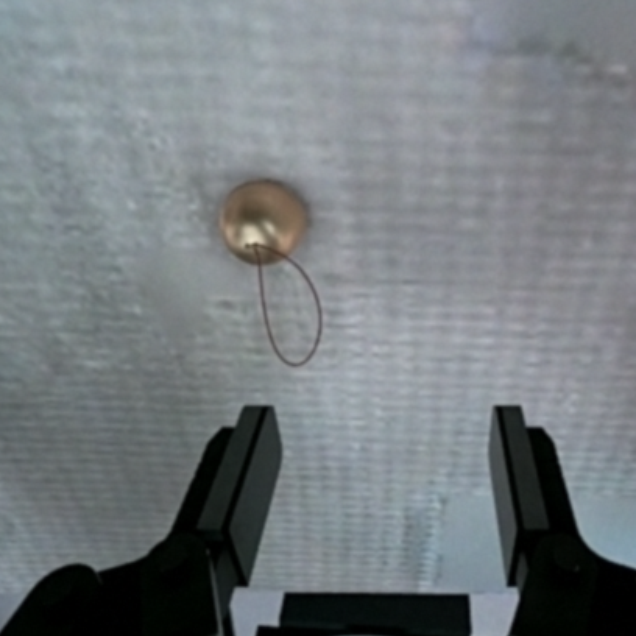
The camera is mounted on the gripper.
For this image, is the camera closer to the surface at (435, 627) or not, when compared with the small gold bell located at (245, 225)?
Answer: nope
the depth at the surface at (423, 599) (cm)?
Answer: 41.0 centimetres
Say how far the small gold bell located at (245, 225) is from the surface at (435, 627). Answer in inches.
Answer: 13.5 inches
